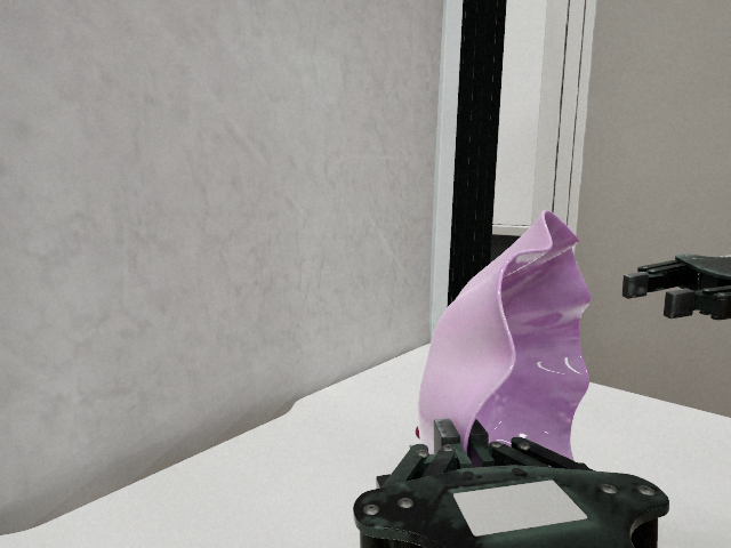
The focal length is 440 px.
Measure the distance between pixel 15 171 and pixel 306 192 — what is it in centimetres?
36.7

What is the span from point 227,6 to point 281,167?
0.690ft

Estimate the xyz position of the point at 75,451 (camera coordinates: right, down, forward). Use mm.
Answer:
(-319, 196, 486)

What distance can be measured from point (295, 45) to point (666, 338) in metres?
1.374

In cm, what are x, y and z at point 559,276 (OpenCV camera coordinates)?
(13.9, 0.2, 31.6)

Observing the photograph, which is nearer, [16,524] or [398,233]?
[16,524]

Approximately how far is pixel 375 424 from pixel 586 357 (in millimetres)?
1167

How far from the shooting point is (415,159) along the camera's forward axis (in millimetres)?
895

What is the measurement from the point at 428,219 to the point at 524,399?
2.147ft

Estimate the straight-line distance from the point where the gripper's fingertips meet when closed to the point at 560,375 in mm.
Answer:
181

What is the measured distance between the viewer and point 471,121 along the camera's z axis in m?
1.223

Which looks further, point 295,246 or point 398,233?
point 398,233

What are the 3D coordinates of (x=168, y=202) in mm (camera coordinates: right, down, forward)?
(-239, -87, 536)

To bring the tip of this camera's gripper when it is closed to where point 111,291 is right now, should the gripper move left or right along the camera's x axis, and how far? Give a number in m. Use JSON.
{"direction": "left", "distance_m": 0.326}

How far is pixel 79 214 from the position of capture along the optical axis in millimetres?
467

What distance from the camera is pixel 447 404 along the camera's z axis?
0.654 ft

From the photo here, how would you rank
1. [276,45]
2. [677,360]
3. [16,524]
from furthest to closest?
[677,360] → [276,45] → [16,524]

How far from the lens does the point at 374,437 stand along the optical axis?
607 mm

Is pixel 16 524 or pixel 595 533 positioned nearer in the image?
pixel 595 533

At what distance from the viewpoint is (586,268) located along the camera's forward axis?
149.7 centimetres

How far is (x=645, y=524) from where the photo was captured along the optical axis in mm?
126

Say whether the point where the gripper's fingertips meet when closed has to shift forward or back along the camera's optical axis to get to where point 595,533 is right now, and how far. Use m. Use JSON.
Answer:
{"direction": "back", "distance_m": 0.083}

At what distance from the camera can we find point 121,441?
0.521 meters

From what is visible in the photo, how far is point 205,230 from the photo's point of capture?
1.889ft

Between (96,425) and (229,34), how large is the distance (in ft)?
1.639

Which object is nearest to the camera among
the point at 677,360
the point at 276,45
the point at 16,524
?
the point at 16,524

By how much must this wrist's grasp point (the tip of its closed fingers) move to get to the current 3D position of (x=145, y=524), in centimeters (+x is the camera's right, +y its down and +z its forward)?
(-25.9, 18.0, 24.9)
